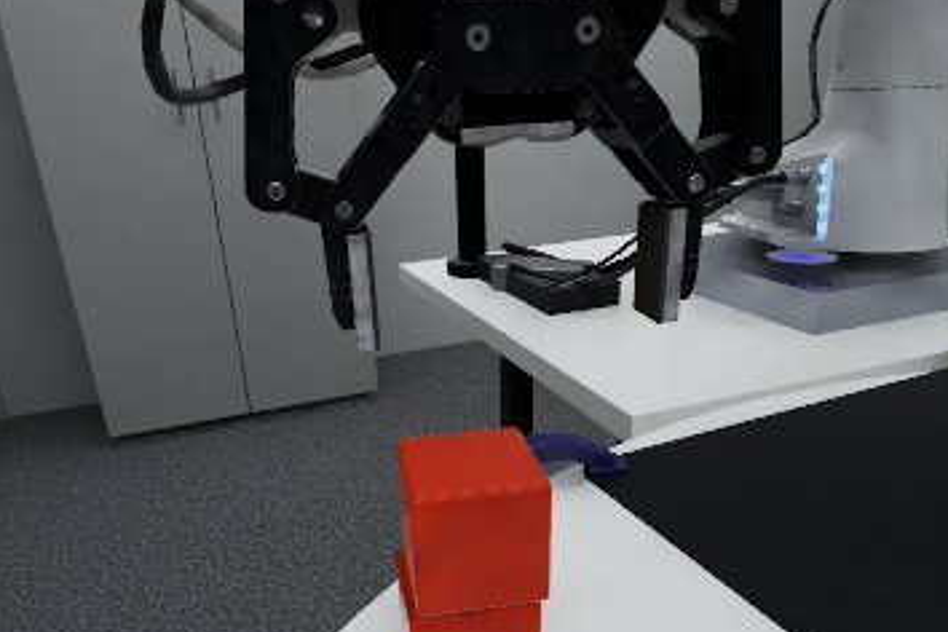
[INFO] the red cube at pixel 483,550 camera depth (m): 0.246
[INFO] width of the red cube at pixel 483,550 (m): 0.050
